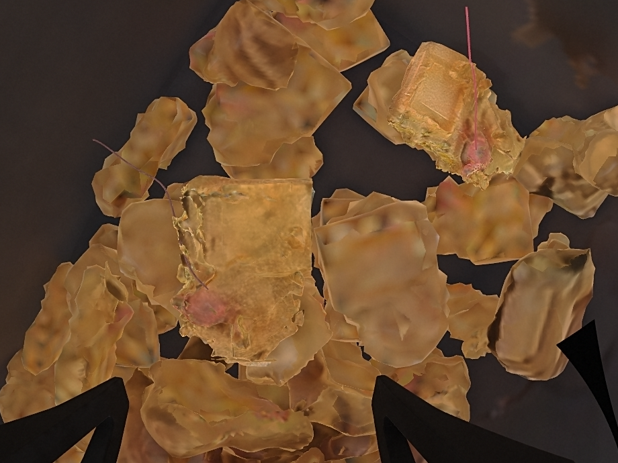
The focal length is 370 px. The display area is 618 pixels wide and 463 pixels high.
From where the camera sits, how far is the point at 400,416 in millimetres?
94

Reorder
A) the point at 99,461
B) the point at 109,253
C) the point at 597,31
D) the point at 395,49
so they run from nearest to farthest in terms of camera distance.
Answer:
the point at 99,461
the point at 597,31
the point at 109,253
the point at 395,49

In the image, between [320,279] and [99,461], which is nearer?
[99,461]

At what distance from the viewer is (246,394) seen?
9.03 inches

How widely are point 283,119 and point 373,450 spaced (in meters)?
0.244

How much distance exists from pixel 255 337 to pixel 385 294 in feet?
0.250

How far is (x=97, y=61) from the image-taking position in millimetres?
174

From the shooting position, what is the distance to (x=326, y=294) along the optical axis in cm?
29.4

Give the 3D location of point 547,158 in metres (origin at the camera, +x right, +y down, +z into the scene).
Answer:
(0.175, -0.048, 0.229)

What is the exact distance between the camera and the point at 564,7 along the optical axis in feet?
0.516

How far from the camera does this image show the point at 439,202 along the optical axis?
0.280 meters

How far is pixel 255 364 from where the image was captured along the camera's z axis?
201 millimetres

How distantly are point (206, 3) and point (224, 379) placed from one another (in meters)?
0.284

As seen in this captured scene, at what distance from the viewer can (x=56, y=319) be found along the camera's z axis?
0.830 feet

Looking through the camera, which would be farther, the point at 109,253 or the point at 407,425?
the point at 109,253

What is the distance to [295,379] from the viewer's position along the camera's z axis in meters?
0.239

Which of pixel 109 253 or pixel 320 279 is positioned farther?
pixel 320 279

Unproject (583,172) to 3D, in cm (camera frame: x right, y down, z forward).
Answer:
(18.1, -3.4, 19.6)

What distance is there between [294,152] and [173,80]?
0.120 m

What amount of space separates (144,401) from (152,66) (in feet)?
0.772

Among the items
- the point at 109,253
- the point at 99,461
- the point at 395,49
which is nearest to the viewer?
the point at 99,461

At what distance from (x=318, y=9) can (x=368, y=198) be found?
130 mm

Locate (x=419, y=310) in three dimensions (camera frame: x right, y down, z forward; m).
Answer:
(0.063, 0.045, 0.204)
